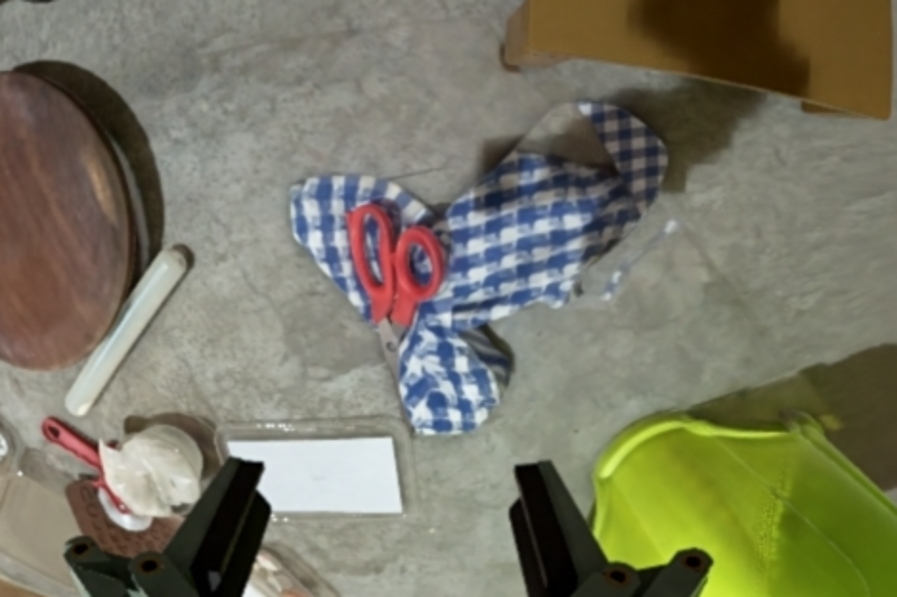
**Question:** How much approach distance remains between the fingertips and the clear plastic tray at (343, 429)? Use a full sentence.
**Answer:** Counting only the direction the gripper points, the clear plastic tray at (343, 429) is ahead of the jaw tips by 273mm.

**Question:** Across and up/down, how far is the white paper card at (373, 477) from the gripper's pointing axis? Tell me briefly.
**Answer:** Go 29mm left and 212mm down.

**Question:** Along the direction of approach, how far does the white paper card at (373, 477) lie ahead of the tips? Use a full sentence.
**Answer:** The approach depth from the fingertips to the white paper card at (373, 477) is about 268mm.

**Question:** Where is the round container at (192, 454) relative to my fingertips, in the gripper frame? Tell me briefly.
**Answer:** Move the gripper 203mm left, 187mm down and 250mm forward.

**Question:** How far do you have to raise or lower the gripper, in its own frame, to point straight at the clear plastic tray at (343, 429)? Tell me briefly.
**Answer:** You'd move 160mm down.

